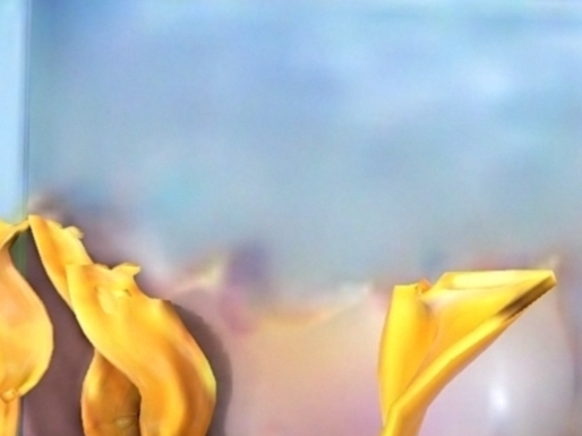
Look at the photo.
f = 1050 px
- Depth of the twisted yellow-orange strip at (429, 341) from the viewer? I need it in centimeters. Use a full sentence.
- The z-distance from the camera to the twisted yellow-orange strip at (429, 341) is 18.7 centimeters.
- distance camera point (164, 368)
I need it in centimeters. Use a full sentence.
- The range from the camera to point (164, 368) is 40.6 centimeters.
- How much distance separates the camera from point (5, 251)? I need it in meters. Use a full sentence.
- Point (5, 251) lies at roughly 0.414 meters from the camera.
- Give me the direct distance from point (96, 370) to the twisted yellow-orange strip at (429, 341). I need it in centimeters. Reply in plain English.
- Straight-line distance, point (96, 370) to the twisted yellow-orange strip at (429, 341): 24.9 centimeters.
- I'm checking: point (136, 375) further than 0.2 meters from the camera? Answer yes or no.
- Yes
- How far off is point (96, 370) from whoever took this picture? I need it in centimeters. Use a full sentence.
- From the lens, point (96, 370) is about 41.2 centimeters away.
